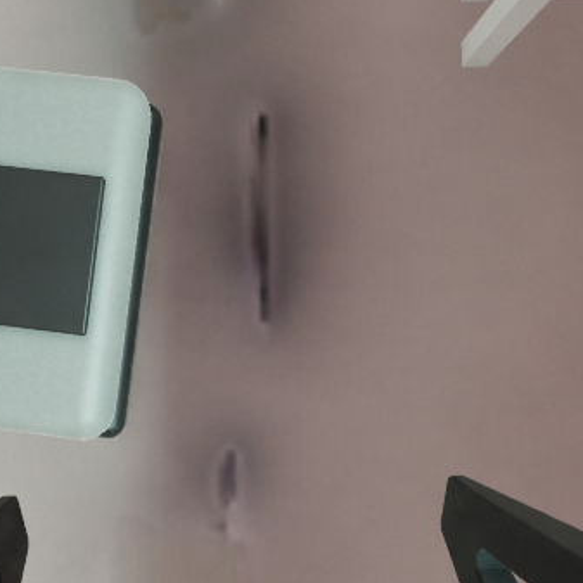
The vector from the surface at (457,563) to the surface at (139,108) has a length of 68.4 centimeters.
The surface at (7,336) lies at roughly 61.6 centimeters from the camera.
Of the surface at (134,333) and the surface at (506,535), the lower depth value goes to the surface at (506,535).
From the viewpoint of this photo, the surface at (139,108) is 68.6 centimeters away.
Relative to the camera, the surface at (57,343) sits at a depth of 62.4 centimeters.
